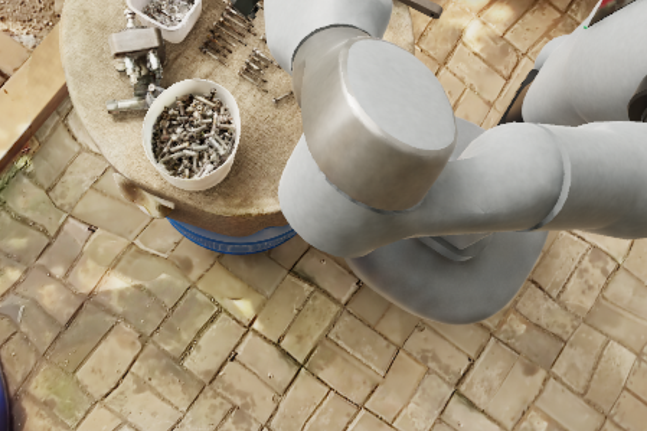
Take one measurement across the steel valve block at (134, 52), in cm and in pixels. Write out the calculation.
Real span ≈ 8.2 cm
Edge pixels: (112, 58), (164, 45)
Apparent span = √((164 − 112)² + (58 − 45)²) = 54 px
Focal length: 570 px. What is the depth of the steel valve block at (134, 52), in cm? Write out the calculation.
Distance from the camera = focal length × real span / apparent span = 570 × 8.2 / 54 = 86.6 cm
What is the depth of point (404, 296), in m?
1.569
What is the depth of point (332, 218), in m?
0.358
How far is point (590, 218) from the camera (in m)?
0.459
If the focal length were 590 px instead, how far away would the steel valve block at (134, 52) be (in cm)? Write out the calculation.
Distance from the camera = focal length × real span / apparent span = 590 × 8.2 / 54 = 89.6 cm
